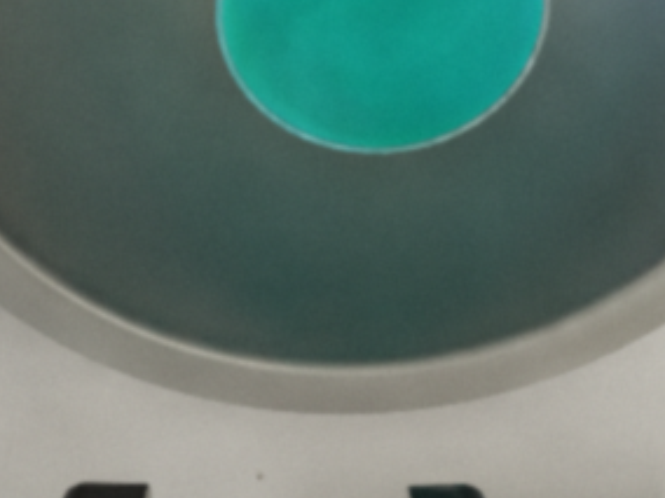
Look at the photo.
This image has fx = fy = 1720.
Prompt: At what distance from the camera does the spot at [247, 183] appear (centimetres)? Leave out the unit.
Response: 31.5

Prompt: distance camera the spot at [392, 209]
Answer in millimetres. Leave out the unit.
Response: 316

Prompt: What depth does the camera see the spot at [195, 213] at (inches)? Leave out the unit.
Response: 12.2

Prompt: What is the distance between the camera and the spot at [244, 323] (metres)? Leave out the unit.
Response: 0.299

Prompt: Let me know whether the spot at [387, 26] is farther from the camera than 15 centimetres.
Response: yes

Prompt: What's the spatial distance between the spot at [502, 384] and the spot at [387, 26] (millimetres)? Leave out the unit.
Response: 65

